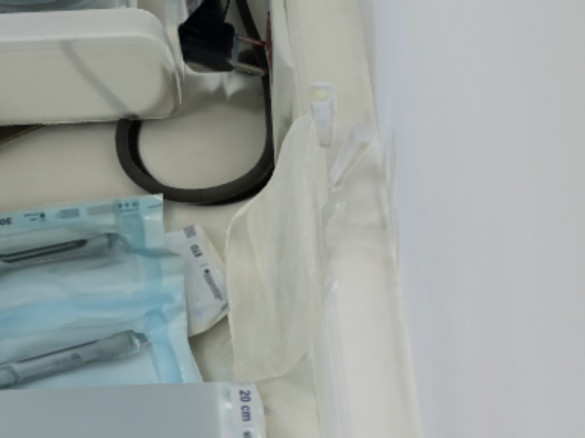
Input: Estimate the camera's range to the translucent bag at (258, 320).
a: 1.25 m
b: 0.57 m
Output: a
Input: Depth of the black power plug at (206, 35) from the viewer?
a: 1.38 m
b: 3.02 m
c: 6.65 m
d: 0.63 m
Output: a
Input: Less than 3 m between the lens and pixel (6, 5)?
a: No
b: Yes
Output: b
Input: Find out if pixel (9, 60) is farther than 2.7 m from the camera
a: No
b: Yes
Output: a
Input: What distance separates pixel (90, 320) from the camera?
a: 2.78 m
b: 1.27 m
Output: b
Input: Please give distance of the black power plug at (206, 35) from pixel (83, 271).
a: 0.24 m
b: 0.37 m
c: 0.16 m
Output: c
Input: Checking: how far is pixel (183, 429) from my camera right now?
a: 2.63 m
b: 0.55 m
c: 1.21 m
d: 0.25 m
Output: c
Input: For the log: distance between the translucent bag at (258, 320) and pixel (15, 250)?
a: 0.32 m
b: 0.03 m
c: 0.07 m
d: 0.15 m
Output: d
